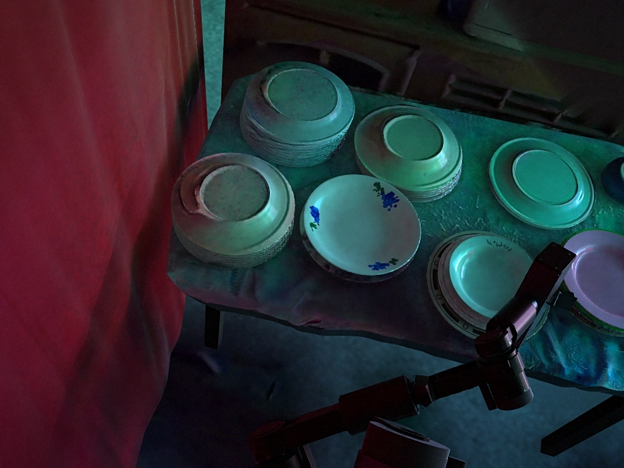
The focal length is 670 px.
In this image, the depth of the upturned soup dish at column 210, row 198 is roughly 1.28 m.
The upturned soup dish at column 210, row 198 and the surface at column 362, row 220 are 0.31 m apart.
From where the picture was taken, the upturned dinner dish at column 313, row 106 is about 1.43 m away.
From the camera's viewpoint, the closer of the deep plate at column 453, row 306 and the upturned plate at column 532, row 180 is the deep plate.
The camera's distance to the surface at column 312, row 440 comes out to 0.98 m.
